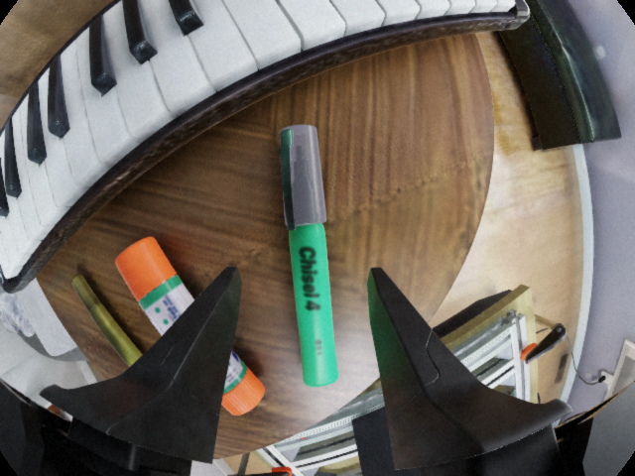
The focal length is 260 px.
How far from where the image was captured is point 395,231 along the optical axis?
5.05 inches

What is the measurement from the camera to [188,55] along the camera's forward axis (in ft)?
0.248

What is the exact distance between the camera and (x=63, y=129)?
0.242 feet

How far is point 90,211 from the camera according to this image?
0.328 ft

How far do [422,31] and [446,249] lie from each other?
4.41 inches

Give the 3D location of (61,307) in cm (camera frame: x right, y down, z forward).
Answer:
(-19.5, 5.3, 12.7)

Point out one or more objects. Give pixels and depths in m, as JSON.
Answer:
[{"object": "bench", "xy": [558, 86], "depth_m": 0.706}, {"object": "olive green highlighter", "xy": [127, 355], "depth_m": 0.119}]

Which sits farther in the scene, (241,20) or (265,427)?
(265,427)

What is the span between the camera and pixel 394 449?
0.217 feet

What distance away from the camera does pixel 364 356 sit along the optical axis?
0.137 metres

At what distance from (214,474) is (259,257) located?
1937 millimetres

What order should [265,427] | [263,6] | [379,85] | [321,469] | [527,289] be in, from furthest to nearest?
[321,469]
[527,289]
[265,427]
[379,85]
[263,6]

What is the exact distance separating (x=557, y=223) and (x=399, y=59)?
1689mm

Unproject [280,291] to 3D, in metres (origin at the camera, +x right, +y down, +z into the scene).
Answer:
(-0.019, 0.027, 0.130)

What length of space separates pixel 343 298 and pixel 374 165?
0.069m

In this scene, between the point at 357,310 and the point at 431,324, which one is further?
the point at 431,324

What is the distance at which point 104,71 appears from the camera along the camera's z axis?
6.7cm

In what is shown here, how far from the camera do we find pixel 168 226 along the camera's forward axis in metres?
0.124
